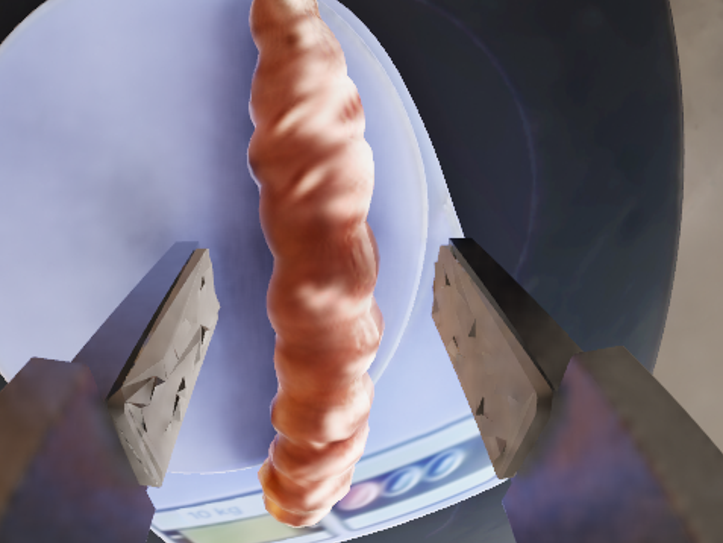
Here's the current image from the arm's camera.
Check the wrist cam and decide if the hand goes up or down to aim at pixel 249,367. Use a full sentence.
Going by the hand-eye camera, the hand must shift toward pixel 249,367 down.

What's the approach distance from the fingertips to pixel 249,367, in mm? Use a full sentence.
Along where the gripper points, the separation between its tips and pixel 249,367 is 9 mm.

Sideways move to line up with pixel 249,367, please. Answer in mm. Use a full sentence.
The left/right gap between the gripper fingers and pixel 249,367 measures 17 mm to the left.

